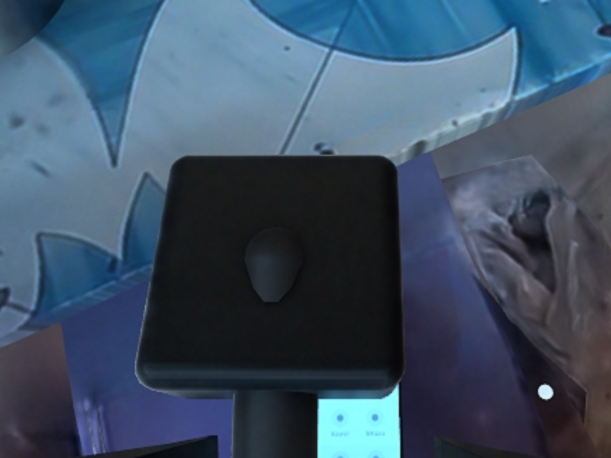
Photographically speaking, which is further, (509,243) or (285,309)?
(509,243)

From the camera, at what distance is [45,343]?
0.279 meters

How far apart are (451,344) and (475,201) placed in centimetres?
7.9

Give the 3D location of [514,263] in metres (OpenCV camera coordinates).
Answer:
(0.113, 0.018, 0.242)

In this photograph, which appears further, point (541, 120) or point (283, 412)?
point (541, 120)

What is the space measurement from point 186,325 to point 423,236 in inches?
7.24

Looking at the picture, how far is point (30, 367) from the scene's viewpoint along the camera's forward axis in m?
0.257

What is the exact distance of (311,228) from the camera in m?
0.079

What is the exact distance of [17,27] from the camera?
171 millimetres

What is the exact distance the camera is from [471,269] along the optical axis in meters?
0.240

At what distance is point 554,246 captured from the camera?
238mm

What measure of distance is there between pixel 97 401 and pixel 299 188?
19.4 centimetres

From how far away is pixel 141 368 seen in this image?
7.3cm

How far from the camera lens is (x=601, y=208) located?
0.253 meters

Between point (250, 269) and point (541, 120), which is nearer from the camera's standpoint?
point (250, 269)

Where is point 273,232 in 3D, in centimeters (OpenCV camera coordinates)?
(-0.5, 0.1, 7.8)
